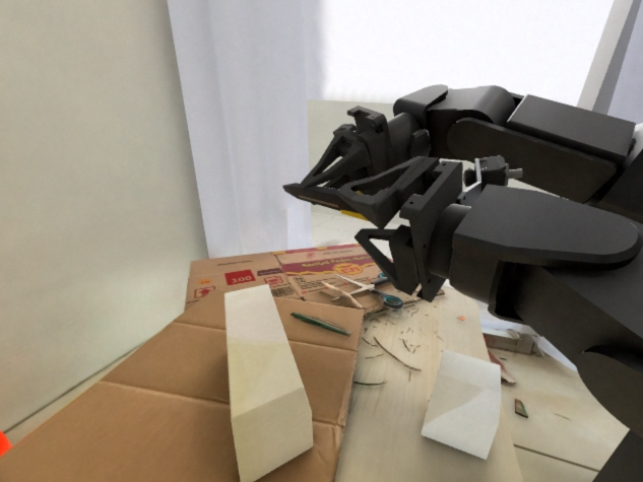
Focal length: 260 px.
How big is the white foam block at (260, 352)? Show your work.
Physical size ≈ 16.1 cm
Opposite edges: (251, 287), (278, 466)
Apparent size = √((278 - 251)² + (466 - 287)²) = 181 px
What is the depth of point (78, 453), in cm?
19.6
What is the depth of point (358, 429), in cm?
23.5
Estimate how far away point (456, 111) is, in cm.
27.0
